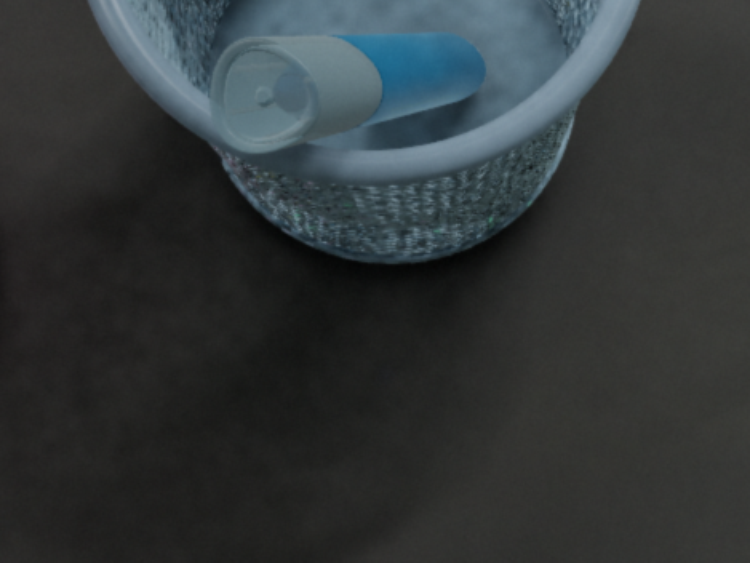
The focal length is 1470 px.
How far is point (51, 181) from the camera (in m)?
0.31
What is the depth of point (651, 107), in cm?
33.2
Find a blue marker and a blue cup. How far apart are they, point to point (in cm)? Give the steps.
Blue marker: pixel (419, 75), depth ≈ 25.2 cm
Blue cup: pixel (451, 208), depth ≈ 26.9 cm
Offset across the image ≈ 2.3 cm
Depth offset = 26.9 − 25.2 = 1.7 cm
Distance = √(offset across the image² + depth offset²) = √(2.3² + 1.7²) = 2.9 cm
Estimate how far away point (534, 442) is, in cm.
31.4
